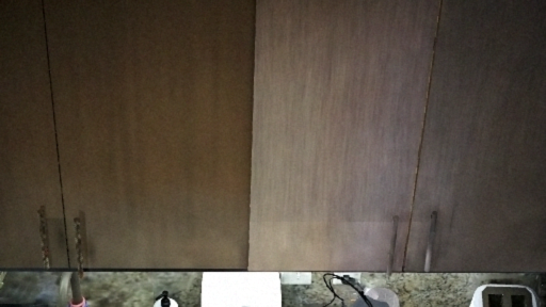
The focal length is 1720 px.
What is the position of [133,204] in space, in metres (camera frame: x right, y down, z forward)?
(-0.309, 0.113, 3.824)

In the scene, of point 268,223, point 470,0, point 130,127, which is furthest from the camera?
point 268,223

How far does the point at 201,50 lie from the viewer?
11.353ft

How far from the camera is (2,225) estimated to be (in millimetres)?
3873

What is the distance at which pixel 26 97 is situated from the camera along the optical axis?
11.666ft

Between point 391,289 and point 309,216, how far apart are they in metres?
0.780

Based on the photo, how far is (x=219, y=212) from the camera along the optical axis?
3.852 meters

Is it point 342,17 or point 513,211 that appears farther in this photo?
point 513,211

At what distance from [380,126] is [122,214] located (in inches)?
25.05

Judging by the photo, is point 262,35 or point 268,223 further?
point 268,223

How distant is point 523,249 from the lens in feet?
13.000

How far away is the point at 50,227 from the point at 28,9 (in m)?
0.686

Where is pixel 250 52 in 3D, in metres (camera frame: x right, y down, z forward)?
(-0.046, -0.203, 3.467)

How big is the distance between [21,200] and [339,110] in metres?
0.754

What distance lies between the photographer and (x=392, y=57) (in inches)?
136.77

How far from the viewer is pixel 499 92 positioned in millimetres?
3558

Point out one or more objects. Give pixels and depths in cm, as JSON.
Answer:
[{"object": "cupboard door", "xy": [355, 101], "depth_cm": 357.2}]

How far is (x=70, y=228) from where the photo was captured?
153.01 inches
